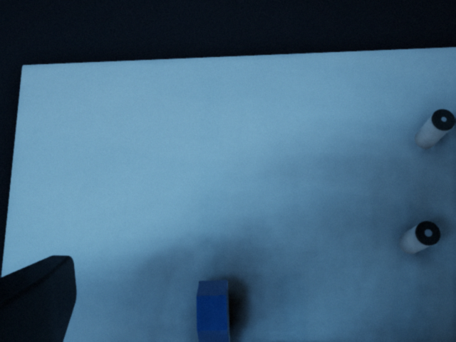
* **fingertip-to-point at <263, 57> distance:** 11.6 cm
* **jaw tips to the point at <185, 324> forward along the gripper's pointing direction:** 5.3 cm
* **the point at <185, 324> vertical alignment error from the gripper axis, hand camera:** Down by 4.6 cm
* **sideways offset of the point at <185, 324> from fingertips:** Left by 2.7 cm
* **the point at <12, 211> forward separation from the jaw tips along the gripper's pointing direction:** 7.5 cm
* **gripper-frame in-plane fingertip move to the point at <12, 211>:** Left by 9.1 cm / down by 1.5 cm
